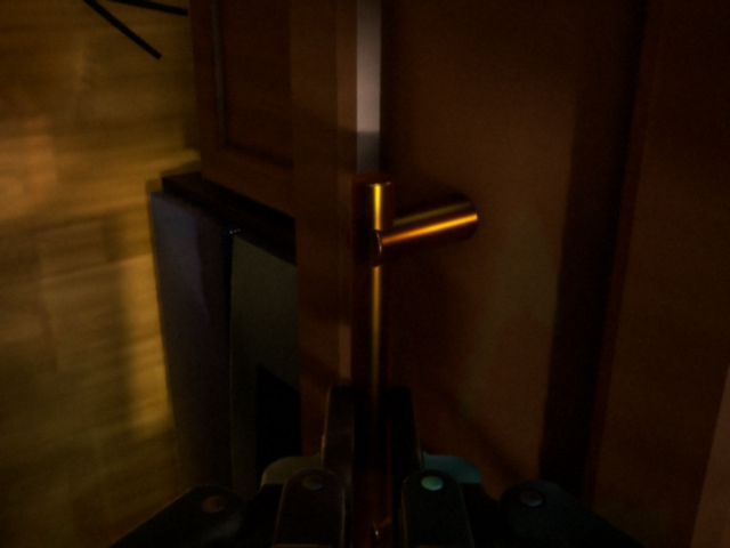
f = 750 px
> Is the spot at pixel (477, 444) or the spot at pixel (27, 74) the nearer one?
spot at pixel (477, 444)
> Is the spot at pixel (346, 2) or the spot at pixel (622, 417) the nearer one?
spot at pixel (622, 417)
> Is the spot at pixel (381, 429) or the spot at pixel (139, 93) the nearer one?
spot at pixel (381, 429)
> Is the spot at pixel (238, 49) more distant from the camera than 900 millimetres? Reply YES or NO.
NO
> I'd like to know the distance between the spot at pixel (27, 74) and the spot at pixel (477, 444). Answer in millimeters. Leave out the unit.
799
